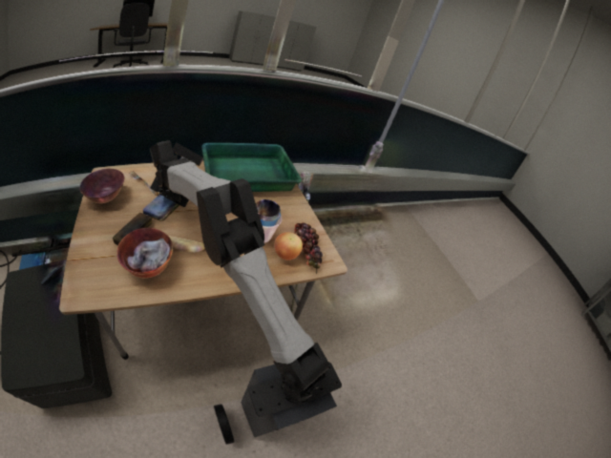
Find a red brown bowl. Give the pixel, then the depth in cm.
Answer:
[142,234], 62.1 cm

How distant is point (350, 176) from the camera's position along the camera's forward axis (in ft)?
4.910

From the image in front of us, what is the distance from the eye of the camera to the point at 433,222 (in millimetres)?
2079

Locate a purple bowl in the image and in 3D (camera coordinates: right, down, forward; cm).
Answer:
(102, 187), at (-69.1, -14.2, 73.8)

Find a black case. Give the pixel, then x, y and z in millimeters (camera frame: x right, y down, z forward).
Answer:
(65, 372), at (-677, 405, 472)

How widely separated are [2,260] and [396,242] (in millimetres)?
2378

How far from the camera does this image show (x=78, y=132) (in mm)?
764

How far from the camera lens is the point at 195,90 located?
2.965 feet

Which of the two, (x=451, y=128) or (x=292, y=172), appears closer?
(x=292, y=172)

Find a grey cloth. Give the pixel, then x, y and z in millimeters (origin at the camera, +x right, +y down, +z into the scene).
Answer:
(158,250), at (-376, 55, 626)

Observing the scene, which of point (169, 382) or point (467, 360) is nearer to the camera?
point (169, 382)

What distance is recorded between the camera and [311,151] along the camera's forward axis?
138.3cm

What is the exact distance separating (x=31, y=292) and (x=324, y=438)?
116.4cm

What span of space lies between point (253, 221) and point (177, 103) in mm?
781

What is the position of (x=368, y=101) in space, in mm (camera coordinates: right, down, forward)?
(331, -665, 1284)

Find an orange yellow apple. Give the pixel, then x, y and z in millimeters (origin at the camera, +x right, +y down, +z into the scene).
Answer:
[287,241], at (-47, 34, 724)

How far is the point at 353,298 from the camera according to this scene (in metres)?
1.306

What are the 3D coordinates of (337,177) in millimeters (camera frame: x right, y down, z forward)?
(175, -280, 1463)

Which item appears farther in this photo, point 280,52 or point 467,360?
point 467,360

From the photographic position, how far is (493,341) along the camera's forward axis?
130.8 centimetres

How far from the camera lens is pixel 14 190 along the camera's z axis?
2.230ft

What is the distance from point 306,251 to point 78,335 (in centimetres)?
76.2
